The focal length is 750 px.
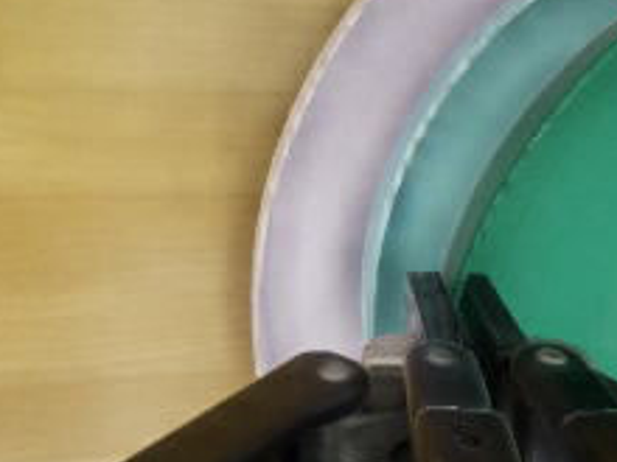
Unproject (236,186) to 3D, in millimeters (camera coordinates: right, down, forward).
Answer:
(-19, -12, 197)

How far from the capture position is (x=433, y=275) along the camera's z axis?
165 mm

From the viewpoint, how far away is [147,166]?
0.617 ft

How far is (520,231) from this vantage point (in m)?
0.179

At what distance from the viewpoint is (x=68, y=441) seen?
0.207 metres

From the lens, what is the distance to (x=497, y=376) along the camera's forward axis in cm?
13.5

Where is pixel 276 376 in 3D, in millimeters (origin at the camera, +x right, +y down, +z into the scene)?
(-5, 22, 116)

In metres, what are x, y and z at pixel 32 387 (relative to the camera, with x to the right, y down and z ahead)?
(-0.074, 0.042, 0.199)

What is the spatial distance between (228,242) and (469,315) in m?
0.073

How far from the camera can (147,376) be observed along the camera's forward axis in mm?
208

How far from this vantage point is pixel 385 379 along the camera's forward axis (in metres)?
0.128

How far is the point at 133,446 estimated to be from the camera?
0.701 ft

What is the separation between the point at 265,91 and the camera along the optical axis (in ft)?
0.624
